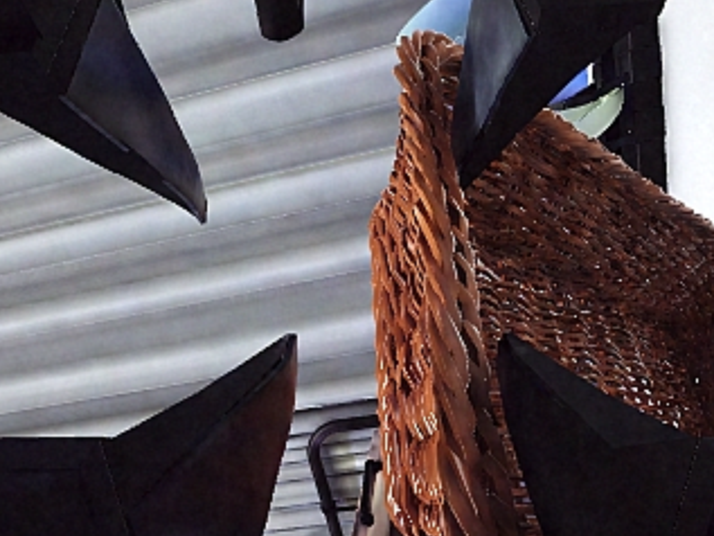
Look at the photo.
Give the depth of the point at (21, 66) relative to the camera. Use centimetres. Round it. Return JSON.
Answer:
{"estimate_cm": 11}
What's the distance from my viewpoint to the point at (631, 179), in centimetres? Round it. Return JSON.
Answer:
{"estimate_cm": 25}
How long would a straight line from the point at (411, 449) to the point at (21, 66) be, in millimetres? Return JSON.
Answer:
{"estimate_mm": 126}
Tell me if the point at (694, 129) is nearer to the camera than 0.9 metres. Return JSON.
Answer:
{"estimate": true}
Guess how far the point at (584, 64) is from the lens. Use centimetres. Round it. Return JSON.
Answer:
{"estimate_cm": 12}
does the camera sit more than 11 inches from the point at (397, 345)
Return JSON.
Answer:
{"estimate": false}
